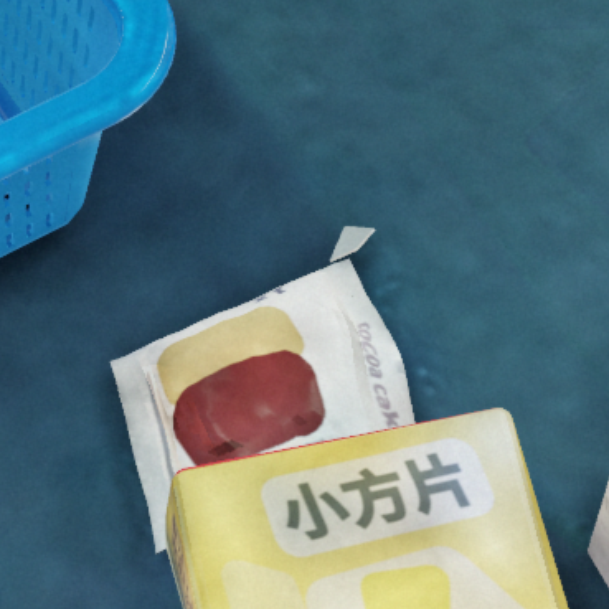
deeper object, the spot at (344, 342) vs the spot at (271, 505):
spot at (344, 342)
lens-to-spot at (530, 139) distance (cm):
71.2
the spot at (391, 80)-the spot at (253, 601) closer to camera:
spot at (253, 601)
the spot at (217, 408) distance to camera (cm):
62.2
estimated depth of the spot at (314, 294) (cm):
65.3
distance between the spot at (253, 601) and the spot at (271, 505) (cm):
3.0
